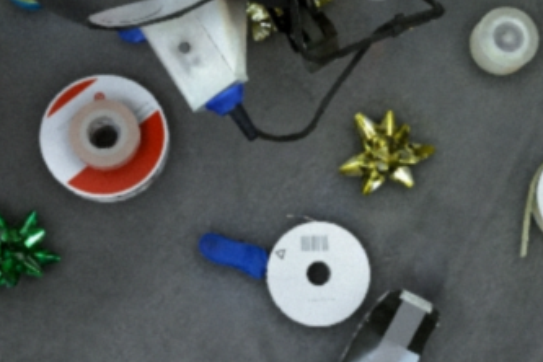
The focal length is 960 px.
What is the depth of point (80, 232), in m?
0.77
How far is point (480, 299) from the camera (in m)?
0.79
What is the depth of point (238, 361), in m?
0.76
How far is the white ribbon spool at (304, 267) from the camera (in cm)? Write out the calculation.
Real size ≈ 8.2 cm
Edge pixels: (272, 251), (365, 297)
Apparent size = √((365 - 272)² + (297 - 251)²) = 104 px
Distance from the camera = focal length × real size / apparent size = 960 × 8.2 / 104 = 75.7 cm
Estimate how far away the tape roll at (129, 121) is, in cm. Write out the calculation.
Real size ≈ 5.4 cm
Edge pixels: (68, 134), (139, 134)
Apparent size = 139 - 68 = 71 px
Distance from the camera = focal length × real size / apparent size = 960 × 5.4 / 71 = 73.0 cm
